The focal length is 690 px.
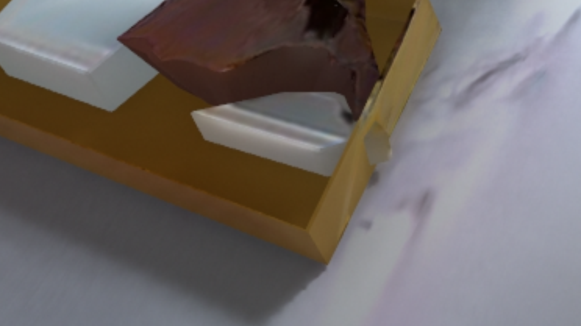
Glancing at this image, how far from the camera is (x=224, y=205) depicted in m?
0.419

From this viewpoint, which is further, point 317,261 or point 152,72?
point 152,72

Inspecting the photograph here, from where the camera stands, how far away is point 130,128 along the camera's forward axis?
20.80 inches

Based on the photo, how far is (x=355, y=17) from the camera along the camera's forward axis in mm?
477

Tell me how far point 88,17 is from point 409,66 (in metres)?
0.252

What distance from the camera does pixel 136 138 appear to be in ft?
1.711

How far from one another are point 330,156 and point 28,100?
0.283 meters

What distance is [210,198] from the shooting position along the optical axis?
42.2 cm

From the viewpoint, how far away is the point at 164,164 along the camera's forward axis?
19.74 inches

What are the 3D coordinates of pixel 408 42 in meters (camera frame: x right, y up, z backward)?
(0.079, 0.080, -0.461)

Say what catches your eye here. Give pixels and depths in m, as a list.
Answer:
- reddish-brown wrapping [327, 41]: 0.467 m

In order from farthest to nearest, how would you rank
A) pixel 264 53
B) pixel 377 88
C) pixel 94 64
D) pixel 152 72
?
1. pixel 152 72
2. pixel 94 64
3. pixel 264 53
4. pixel 377 88

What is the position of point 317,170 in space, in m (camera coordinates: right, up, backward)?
(0.018, -0.005, -0.447)

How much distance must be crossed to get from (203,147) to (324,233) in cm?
13.5

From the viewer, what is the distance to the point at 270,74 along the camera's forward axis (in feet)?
1.552

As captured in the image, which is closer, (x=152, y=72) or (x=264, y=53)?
(x=264, y=53)

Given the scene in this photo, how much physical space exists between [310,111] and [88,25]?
0.659 feet

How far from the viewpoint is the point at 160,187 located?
18.02 inches
